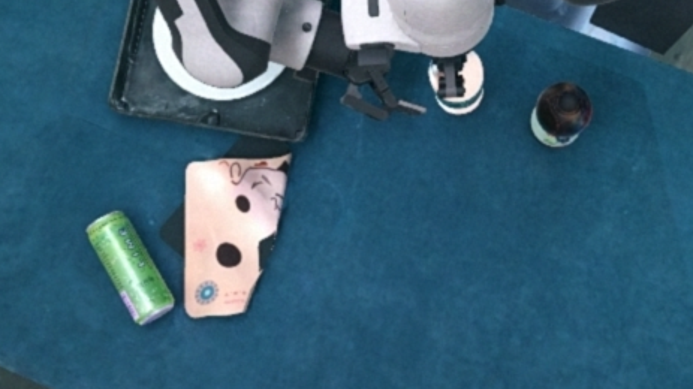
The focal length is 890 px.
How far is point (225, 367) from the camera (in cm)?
117.8
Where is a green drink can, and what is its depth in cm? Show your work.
Position in the image: (138, 296)
Endpoints: (102, 216), (158, 316)
Size in the image = sqrt((158 - 102)**2 + (316 - 216)**2) = 115 px
Actual size ~ 15.0 cm
Distance = focal length * actual size / size in the image = 890 * 15.0 / 115 = 116.1 cm
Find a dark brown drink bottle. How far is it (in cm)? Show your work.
Position in the image: (553, 127)
Endpoints: (536, 103), (585, 127)
Size in the image = sqrt((585 - 536)**2 + (127 - 103)**2) = 55 px
Actual size ~ 6.4 cm
Distance = focal length * actual size / size in the image = 890 * 6.4 / 55 = 103.6 cm
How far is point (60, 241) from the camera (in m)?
1.219
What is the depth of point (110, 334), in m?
1.195
